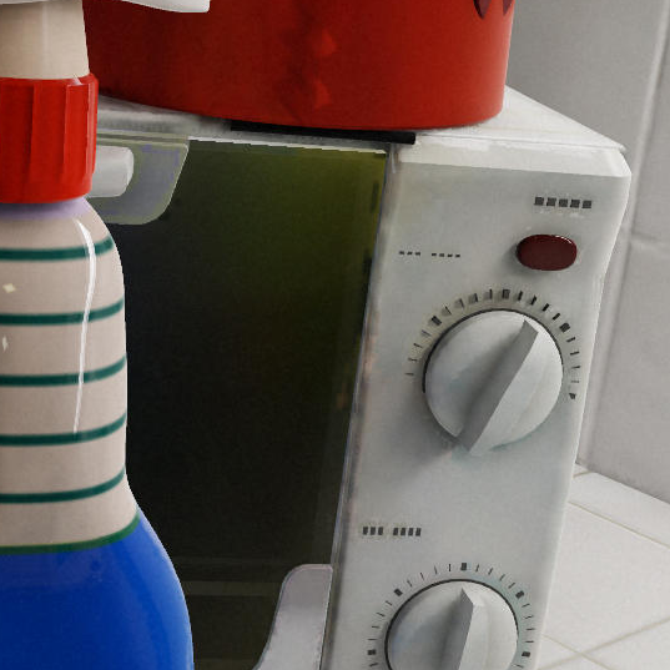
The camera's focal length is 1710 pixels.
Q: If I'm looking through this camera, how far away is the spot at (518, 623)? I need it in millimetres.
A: 451 millimetres
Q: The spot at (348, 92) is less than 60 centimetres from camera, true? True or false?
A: true
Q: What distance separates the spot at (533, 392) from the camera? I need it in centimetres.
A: 42.6 centimetres
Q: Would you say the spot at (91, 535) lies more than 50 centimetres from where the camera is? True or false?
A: false
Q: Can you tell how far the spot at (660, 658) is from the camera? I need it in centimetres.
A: 60.2 centimetres
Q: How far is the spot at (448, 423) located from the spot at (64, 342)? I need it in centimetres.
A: 16.3 centimetres
